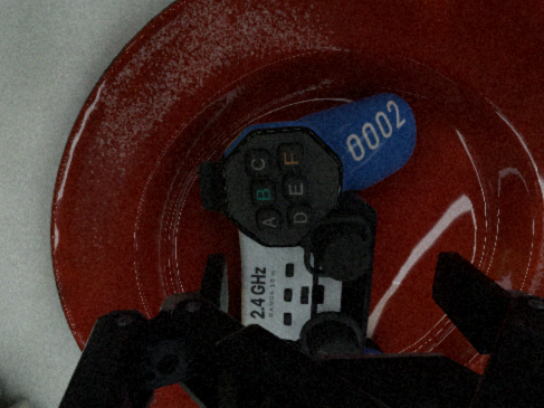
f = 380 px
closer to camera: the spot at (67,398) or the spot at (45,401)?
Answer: the spot at (67,398)
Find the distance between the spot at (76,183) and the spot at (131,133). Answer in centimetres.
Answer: approximately 3.1 centimetres
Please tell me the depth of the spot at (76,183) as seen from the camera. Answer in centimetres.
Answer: approximately 15.4 centimetres
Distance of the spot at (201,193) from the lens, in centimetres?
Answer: approximately 15.4 centimetres
